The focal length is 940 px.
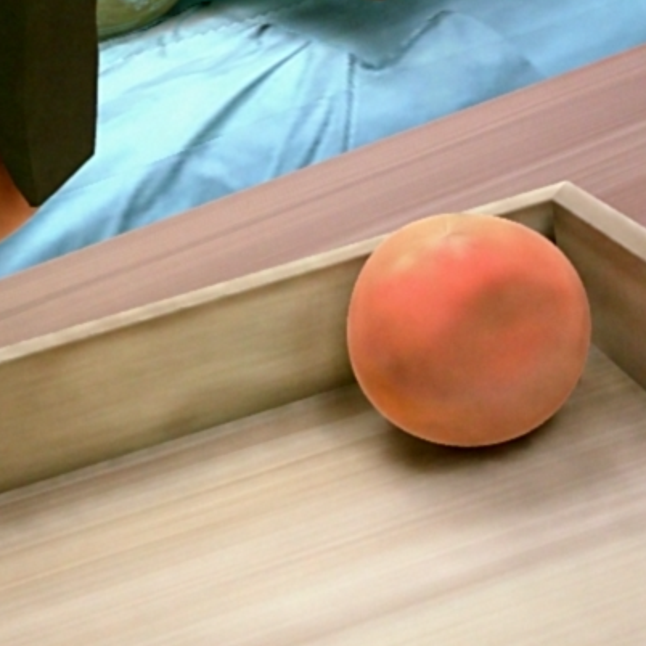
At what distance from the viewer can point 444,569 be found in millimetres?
172

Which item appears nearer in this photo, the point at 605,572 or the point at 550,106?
the point at 605,572

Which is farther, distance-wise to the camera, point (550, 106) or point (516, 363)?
point (550, 106)

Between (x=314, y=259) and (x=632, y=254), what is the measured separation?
0.07m

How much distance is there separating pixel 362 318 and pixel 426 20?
1.808 feet

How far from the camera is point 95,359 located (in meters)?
0.22

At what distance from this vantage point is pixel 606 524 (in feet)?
0.57

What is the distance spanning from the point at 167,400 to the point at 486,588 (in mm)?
94

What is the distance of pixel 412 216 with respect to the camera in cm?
33.2

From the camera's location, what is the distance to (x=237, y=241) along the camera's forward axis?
0.35 m

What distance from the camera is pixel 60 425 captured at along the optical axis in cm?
22.1

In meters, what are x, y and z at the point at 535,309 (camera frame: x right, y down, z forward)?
(0.041, -0.003, 0.182)

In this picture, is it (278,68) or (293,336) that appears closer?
(293,336)

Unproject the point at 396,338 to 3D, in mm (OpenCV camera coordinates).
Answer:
(14, 3, 186)

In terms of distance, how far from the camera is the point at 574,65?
695 millimetres

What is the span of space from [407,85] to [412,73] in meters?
0.01

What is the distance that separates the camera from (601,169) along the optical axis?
332 millimetres

